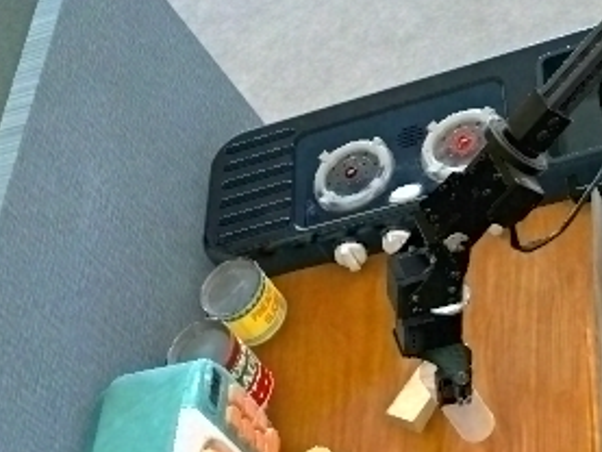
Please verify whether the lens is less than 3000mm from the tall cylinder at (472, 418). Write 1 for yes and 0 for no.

1

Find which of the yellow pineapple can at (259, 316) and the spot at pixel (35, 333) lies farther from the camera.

yellow pineapple can at (259, 316)

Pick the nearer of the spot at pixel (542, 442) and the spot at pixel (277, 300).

spot at pixel (542, 442)

